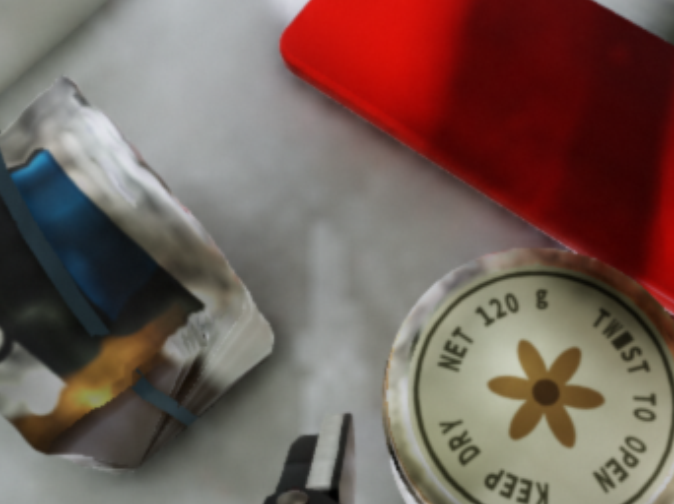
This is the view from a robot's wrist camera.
Prompt: right shift needed to reach the packet?
Response: nope

Prompt: What translation, sideways and vertical only, points the jaws at the spot at [249, 83] (cm)? Roughly is fine.
Response: left: 9, up: 10

Prompt: How far above or below the gripper's pointing line does the packet sit in the in-hand camera (cm)? Roughly is fine.
Response: up: 4

Prompt: Distance from the jaw tips to the packet along the approach axis (cm)? Roughly is fine. Leave out the unit.
Response: 3

